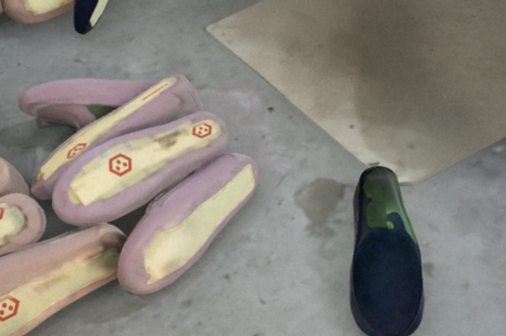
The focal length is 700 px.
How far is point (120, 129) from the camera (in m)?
0.90
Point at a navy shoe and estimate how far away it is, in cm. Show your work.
Pixel: (381, 275)
Edge pixels: (353, 254), (420, 254)
Size in the image = 420 - 353 = 67 px
True size ≈ 7.5 cm
Depth = focal length * true size / size in the image = 700 * 7.5 / 67 = 78.4 cm
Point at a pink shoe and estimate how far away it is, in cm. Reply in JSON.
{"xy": [52, 285], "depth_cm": 78.9}
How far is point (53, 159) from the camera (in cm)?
93.5
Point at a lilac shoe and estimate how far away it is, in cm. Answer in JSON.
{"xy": [145, 266], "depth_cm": 79.9}
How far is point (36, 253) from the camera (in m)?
0.78
